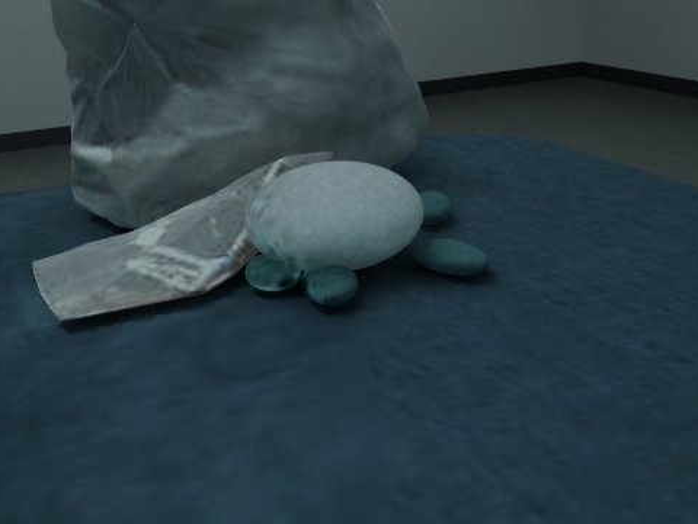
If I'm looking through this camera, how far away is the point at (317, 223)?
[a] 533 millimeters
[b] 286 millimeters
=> b
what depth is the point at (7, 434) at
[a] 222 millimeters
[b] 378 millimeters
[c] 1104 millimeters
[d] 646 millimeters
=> a
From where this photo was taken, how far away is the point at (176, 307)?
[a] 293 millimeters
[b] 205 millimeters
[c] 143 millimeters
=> a
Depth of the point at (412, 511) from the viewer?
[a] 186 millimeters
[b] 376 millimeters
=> a
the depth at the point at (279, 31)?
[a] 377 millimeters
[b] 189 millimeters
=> a
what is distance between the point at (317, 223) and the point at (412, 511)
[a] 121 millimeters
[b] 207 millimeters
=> a
